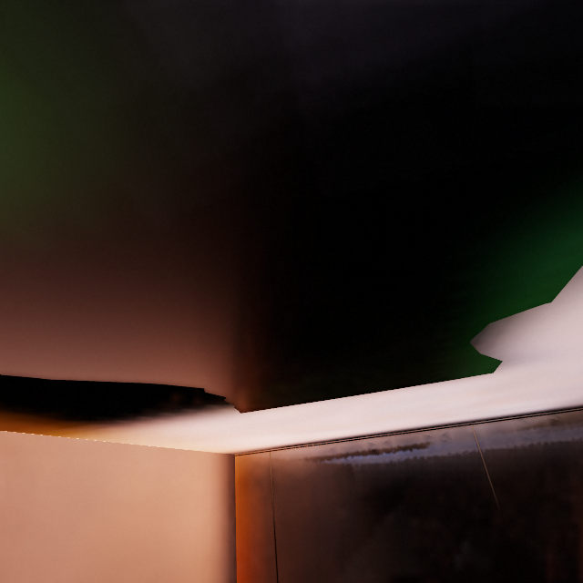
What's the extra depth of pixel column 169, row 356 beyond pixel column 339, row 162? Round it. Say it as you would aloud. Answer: Six inches.
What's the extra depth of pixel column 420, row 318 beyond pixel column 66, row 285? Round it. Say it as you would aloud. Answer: Three inches.
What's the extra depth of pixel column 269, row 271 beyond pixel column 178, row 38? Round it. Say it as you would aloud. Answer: Four inches.
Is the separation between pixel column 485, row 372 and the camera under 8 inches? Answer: No.
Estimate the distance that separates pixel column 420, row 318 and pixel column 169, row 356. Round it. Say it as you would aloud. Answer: Eight inches.
